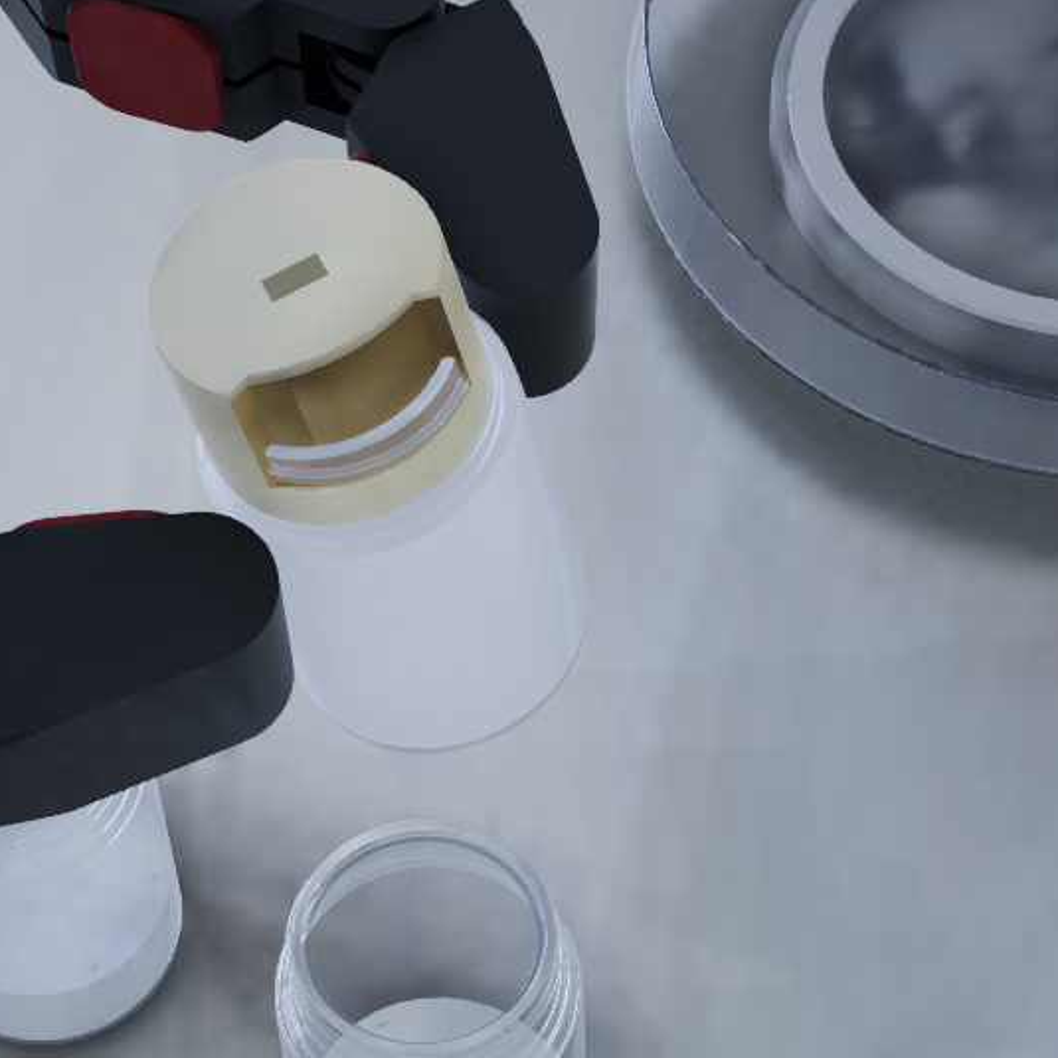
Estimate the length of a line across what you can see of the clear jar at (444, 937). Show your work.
Real span: about 5.1 cm
Endpoints: (285, 937), (571, 937)
Apparent span = 571 - 285 = 286 px
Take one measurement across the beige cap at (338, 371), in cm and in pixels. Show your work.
Real span: about 5.6 cm
Endpoints: (244, 176), (402, 502)
Apparent span = sqrt((402 - 244)^2 + (502 - 176)^2) = 362 px
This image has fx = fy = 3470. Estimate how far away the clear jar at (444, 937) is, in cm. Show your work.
Distance from the camera = focal length * real span / apparent span = 3470 * 5.1 / 286 = 61.9 cm
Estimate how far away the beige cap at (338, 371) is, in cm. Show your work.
Distance from the camera = focal length * real span / apparent span = 3470 * 5.6 / 362 = 53.7 cm
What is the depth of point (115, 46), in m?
0.590
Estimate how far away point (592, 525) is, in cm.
75.0
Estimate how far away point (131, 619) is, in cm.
53.3
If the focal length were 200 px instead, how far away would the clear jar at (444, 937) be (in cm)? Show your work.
Distance from the camera = focal length * real span / apparent span = 200 * 5.1 / 286 = 3.6 cm
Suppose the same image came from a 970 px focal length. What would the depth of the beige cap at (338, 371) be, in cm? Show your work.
Distance from the camera = focal length * real span / apparent span = 970 * 5.6 / 362 = 15.0 cm
